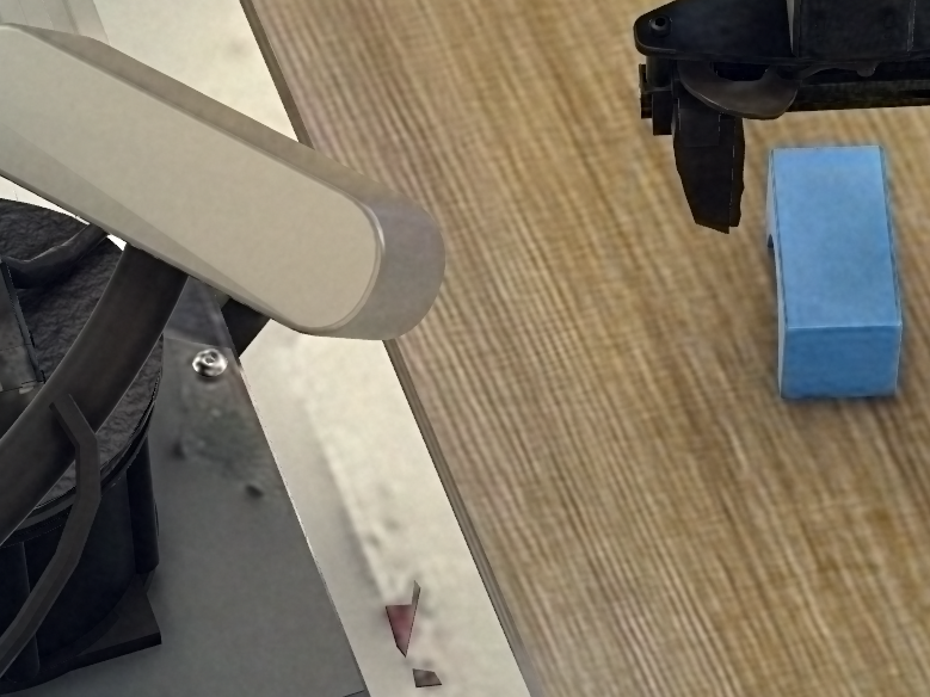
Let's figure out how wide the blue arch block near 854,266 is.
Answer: around 3.0 cm
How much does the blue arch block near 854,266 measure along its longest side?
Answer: around 6.6 cm
